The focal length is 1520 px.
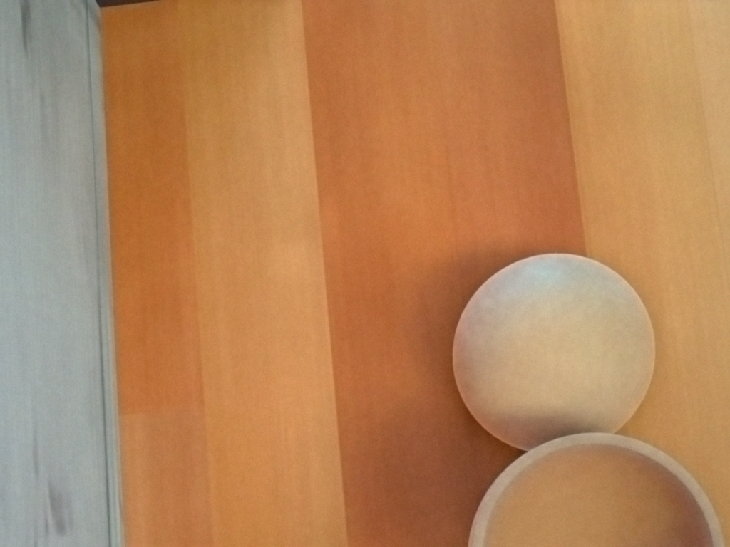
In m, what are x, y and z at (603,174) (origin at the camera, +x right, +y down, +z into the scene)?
(0.055, -0.023, 0.348)

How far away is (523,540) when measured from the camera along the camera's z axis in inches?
11.47

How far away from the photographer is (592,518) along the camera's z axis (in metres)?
0.29

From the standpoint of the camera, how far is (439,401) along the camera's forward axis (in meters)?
0.34

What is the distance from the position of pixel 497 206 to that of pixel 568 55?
0.131 ft

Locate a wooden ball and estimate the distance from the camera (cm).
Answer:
[519, 357], 30.0 cm

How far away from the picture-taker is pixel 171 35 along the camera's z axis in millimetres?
364

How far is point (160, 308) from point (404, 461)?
0.218 feet

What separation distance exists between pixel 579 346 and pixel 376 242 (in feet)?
0.22

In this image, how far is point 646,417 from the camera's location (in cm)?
33.5

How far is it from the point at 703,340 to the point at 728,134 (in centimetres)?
4.8

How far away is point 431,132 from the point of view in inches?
13.92

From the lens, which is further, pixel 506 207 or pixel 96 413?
pixel 506 207

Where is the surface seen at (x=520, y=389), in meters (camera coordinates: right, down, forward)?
(0.031, 0.023, 0.302)

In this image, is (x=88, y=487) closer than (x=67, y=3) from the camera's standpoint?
Yes

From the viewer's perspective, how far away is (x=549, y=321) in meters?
0.30

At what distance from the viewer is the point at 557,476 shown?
0.29 m

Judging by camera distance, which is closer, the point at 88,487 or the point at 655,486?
the point at 655,486
